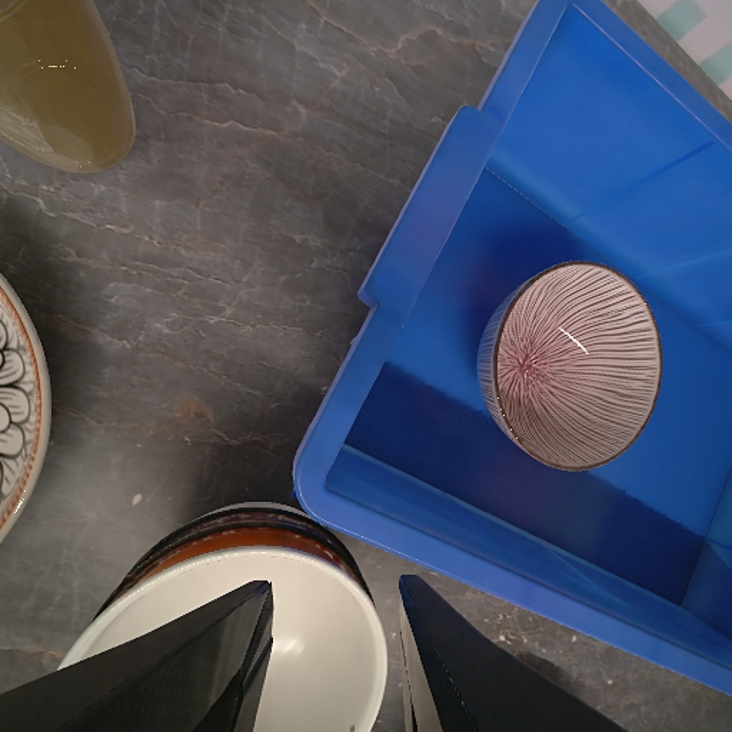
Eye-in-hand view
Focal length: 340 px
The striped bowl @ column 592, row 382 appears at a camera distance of 22.1cm.
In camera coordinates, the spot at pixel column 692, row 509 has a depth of 27.5cm.
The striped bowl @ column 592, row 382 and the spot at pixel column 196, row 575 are 25.1cm apart.
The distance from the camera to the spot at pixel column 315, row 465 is 11.6cm.
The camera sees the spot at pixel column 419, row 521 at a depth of 13.5cm.
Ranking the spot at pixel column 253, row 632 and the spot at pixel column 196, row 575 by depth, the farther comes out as the spot at pixel column 196, row 575.
